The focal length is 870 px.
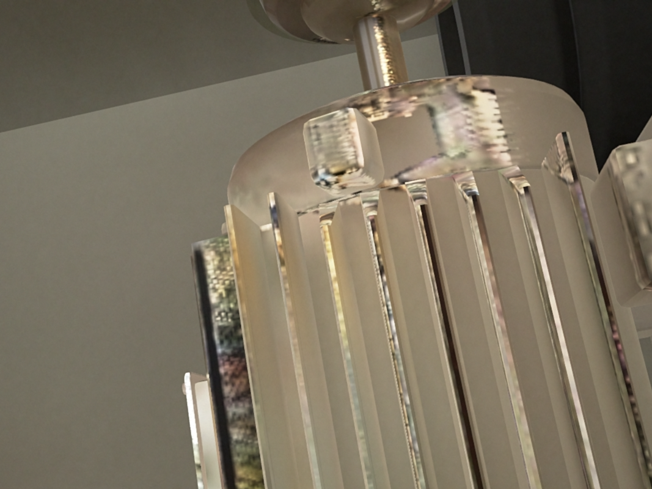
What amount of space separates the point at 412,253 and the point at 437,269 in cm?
2.8

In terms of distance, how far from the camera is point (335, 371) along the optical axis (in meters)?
0.279

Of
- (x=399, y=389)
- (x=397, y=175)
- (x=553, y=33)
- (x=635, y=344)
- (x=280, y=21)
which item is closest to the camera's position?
(x=399, y=389)

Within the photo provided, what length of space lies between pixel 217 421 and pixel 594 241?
134mm

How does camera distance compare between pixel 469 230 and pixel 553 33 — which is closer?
pixel 469 230

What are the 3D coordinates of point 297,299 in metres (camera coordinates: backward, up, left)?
(-0.264, -0.017, 0.009)

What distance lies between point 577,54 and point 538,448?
1587 millimetres

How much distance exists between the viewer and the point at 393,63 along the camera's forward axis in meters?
0.356

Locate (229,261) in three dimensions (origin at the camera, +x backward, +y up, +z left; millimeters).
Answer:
(-302, -6, 34)

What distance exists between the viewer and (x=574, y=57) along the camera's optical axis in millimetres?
1718

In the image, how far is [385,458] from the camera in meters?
0.266

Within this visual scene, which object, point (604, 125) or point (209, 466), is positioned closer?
point (209, 466)

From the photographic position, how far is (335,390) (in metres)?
0.279

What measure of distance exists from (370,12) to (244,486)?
0.640 ft

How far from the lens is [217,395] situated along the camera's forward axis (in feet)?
0.958

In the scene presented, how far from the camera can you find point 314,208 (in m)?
0.290

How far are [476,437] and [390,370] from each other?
3.9 cm

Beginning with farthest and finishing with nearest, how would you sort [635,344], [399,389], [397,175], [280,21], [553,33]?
1. [553,33]
2. [280,21]
3. [635,344]
4. [397,175]
5. [399,389]

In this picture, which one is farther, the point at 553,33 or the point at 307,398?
the point at 553,33

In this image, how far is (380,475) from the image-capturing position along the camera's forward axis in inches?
9.78

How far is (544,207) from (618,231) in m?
0.029

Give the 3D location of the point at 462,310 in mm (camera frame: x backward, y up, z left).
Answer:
(-269, -20, -42)

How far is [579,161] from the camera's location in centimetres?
30.5
